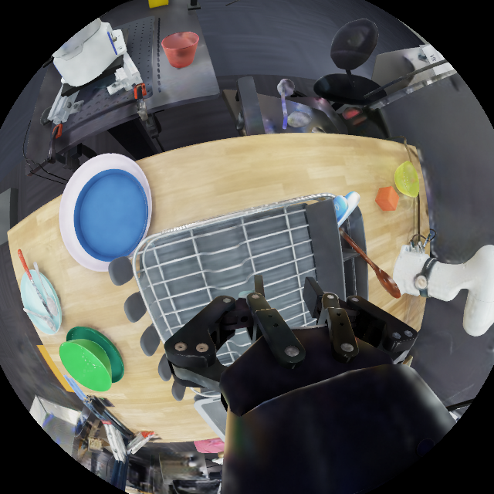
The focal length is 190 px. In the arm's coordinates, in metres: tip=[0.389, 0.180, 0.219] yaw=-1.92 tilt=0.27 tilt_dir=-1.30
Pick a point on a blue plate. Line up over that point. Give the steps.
Blue plate: pixel (106, 210)
Where the gripper would land: (243, 255)
Gap right in the picture ≈ -0.287 m
Gap up in the picture ≈ 0.083 m
Picture right, in the arm's axes = (cos(yaw), sin(yaw)) = (cos(-1.92), sin(-1.92)) = (-0.342, -0.940)
Picture up, in the arm's axes = (-sin(yaw), cos(yaw)) = (0.940, -0.342)
Move = gap right · picture right + gap up · picture up = -0.287 · (-0.342, -0.940) + 0.083 · (0.940, -0.342) = (0.176, 0.241) m
Goal = tip + move = (0.389, 0.180) + (0.176, 0.241) = (0.565, 0.421) m
Distance to move = √(0.176² + 0.241²) = 0.298 m
Lined up already (within 0.02 m)? 0.298 ≥ 0.02, so no
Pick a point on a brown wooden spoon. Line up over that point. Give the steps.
Brown wooden spoon: pixel (381, 275)
Where the gripper would land: (243, 255)
Gap right in the picture ≈ 0.200 m
Gap up in the picture ≈ -0.010 m
Picture right, in the arm's axes = (cos(yaw), sin(yaw)) = (cos(-1.92), sin(-1.92)) = (-0.342, -0.940)
Picture up, in the arm's axes = (-sin(yaw), cos(yaw)) = (0.940, -0.342)
Move = gap right · picture right + gap up · picture up = 0.200 · (-0.342, -0.940) + (-0.010) · (0.940, -0.342) = (-0.078, -0.185) m
Goal = tip + move = (0.389, 0.180) + (-0.078, -0.185) = (0.311, -0.005) m
Distance to move = √((-0.078)² + (-0.185)²) = 0.201 m
Lined up already (within 0.02 m)? 0.201 ≥ 0.02, so no
